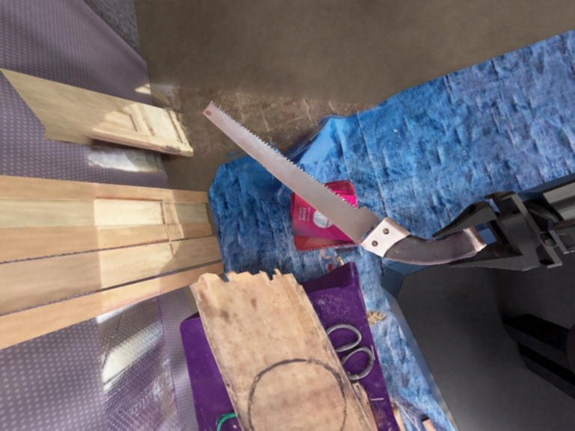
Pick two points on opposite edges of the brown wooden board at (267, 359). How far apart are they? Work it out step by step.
True size ≈ 23.1 cm
Opposite edges: (222, 377), (328, 336)
Size in the image = √((328 − 222)² + (377 − 336)²) = 114 px
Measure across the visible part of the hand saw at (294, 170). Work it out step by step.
True size ≈ 41.1 cm
Opposite edges: (211, 102), (368, 230)
Size in the image = √((368 − 211)² + (230 − 102)²) = 203 px
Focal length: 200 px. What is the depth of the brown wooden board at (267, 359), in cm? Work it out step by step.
Depth = focal length × true size / size in the image = 200 × 23.1 / 114 = 40.5 cm
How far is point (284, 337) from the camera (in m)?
0.41
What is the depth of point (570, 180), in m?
0.24
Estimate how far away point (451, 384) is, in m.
0.66
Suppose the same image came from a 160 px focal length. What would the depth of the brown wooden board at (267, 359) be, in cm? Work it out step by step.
Depth = focal length × true size / size in the image = 160 × 23.1 / 114 = 32.4 cm
